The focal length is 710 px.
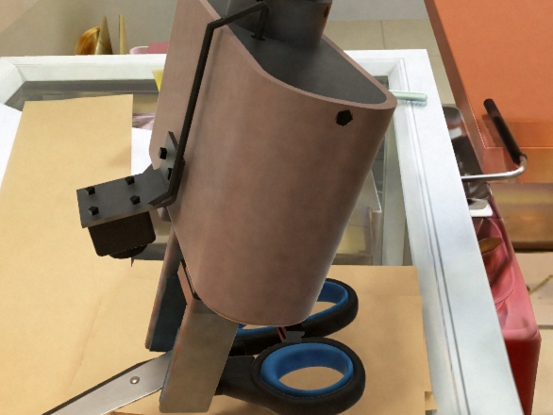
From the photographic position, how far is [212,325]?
0.955 feet

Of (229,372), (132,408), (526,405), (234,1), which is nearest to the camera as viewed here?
(234,1)

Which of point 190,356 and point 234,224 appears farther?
point 190,356

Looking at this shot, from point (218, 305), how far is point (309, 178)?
55 millimetres

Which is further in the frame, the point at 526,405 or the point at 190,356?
the point at 526,405

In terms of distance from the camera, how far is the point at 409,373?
1.242 feet

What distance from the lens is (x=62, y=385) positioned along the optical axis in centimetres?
39.3

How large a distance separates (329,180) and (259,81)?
0.118 ft

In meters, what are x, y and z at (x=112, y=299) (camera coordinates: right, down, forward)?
(-0.103, 0.058, 0.447)

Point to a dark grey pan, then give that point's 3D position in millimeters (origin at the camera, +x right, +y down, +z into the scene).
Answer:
(460, 146), at (378, -125, 1467)

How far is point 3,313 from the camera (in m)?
0.45

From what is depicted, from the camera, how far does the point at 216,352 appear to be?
30.0 cm

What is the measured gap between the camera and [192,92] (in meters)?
0.25

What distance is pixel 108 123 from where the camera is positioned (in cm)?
67.3

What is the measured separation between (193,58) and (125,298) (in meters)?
0.21

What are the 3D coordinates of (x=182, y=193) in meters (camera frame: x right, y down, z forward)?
(-0.035, -0.005, 0.269)

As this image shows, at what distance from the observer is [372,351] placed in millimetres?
394

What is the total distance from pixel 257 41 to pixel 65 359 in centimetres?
25.2
